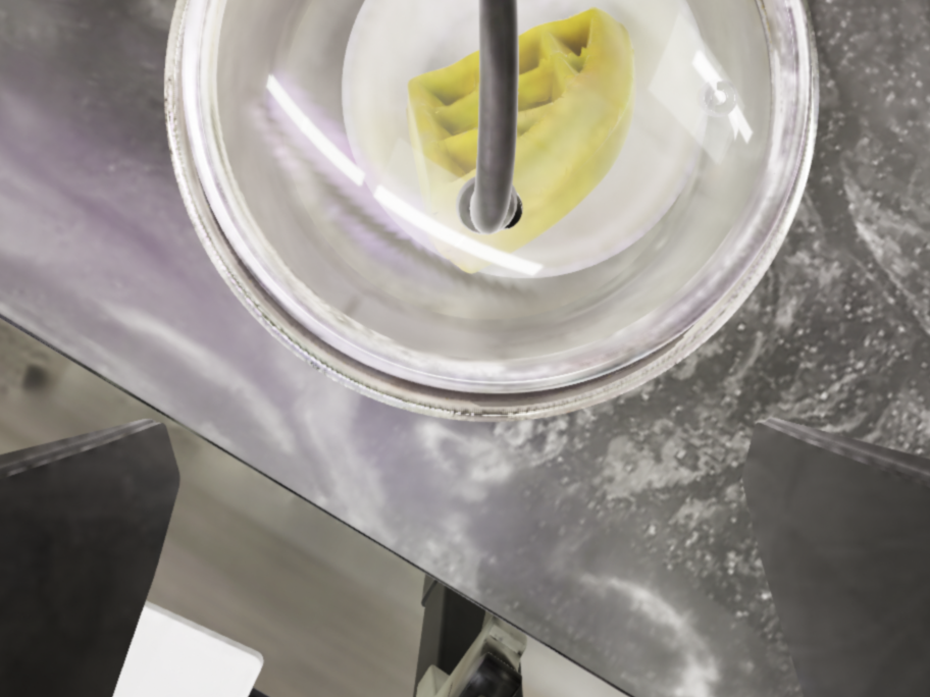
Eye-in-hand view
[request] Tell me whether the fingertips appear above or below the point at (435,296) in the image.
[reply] below
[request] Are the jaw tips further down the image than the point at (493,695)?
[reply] nope
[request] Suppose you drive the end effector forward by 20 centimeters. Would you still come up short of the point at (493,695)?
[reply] nope
